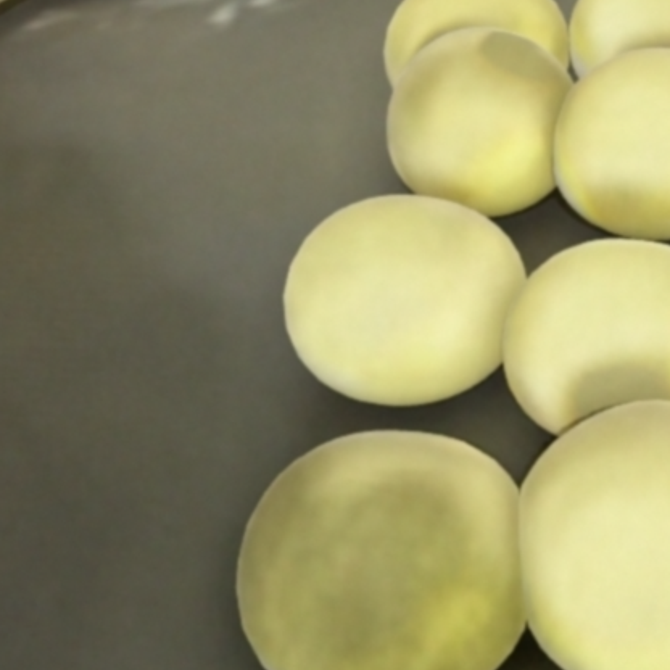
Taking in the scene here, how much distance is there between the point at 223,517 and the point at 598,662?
0.060 metres

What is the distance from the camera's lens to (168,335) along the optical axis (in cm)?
19.5

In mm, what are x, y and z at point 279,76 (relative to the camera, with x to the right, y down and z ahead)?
(-12, -54, 252)

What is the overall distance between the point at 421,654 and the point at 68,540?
0.062 m

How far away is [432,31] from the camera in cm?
20.7

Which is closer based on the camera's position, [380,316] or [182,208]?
[380,316]

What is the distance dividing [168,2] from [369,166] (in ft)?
0.319

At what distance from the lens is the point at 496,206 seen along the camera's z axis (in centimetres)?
19.3

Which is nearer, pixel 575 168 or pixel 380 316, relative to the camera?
pixel 380 316

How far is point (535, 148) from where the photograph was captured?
18.6cm

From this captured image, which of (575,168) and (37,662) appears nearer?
(37,662)

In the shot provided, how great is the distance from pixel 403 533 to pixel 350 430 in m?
0.048

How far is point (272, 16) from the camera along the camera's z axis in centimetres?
27.3

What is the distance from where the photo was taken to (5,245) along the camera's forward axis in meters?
0.224

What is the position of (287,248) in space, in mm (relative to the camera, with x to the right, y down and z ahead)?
(-8, -15, 206)

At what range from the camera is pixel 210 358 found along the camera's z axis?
189 millimetres

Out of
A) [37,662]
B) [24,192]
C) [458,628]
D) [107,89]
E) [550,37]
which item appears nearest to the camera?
[458,628]

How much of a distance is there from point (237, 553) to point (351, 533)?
0.038 meters

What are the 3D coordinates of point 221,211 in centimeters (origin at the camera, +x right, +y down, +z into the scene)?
(-2.0, -2.2, 21.8)

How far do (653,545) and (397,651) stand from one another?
2.7 cm

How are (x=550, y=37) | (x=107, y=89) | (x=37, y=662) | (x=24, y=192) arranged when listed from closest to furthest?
1. (x=37, y=662)
2. (x=550, y=37)
3. (x=24, y=192)
4. (x=107, y=89)

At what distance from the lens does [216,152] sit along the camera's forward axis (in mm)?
234

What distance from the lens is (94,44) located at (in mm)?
280
